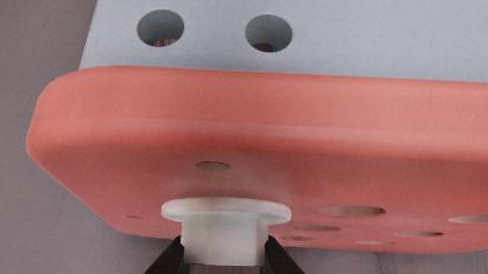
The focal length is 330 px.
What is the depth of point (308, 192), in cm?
6.9
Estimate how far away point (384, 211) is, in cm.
8.5
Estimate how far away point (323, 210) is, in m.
0.092
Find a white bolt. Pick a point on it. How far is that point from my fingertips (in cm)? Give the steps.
Where the fingertips would meet: pixel (225, 253), depth ≈ 9.1 cm
White bolt: pixel (222, 230), depth ≈ 7.4 cm
Forward = object depth − fingertip depth = 7.4 − 9.1 = -1.7 cm
Right of the fingertips ≈ 0.0 cm
Down from the fingertips ≈ -1.1 cm
Total distance = √(forward² + right² + down²) = √((-1.7)² + 0.0² + (-1.1)²) = 2.0 cm
